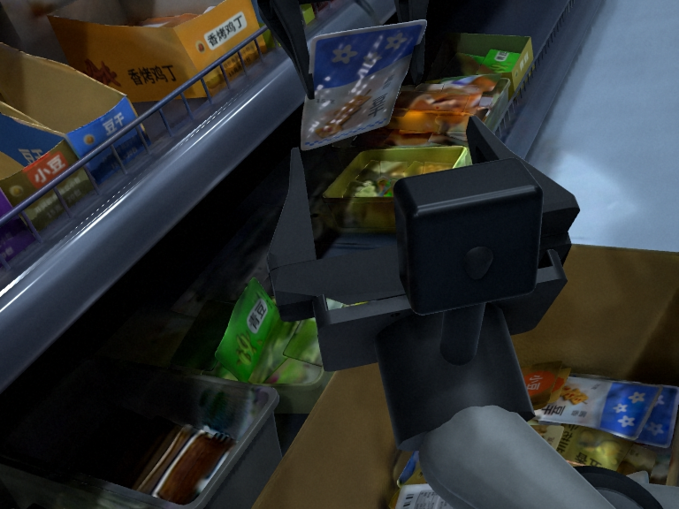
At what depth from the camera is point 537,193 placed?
0.200 metres

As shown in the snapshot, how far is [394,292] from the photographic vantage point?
0.271 meters

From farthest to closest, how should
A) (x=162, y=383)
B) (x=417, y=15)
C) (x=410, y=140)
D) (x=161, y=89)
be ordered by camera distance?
(x=410, y=140)
(x=162, y=383)
(x=161, y=89)
(x=417, y=15)

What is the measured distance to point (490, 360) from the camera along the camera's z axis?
265mm

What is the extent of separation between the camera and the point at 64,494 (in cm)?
67.7

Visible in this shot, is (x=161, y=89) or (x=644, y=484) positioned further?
(x=161, y=89)

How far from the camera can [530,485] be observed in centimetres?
23.4

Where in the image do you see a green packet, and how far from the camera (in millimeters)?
(251, 327), 807 millimeters

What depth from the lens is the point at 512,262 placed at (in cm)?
21.3

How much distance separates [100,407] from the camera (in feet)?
2.781

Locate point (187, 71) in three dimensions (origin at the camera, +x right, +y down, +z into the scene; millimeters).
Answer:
(-140, -170, 638)

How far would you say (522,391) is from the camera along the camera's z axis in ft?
0.878

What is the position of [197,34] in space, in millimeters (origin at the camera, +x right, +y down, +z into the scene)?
(-131, -202, 635)

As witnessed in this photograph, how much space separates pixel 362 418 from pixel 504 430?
0.320 metres

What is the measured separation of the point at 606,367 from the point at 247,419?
14.48 inches

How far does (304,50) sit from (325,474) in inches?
12.06

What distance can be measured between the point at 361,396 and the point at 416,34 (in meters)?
0.295

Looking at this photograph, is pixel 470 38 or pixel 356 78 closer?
pixel 356 78
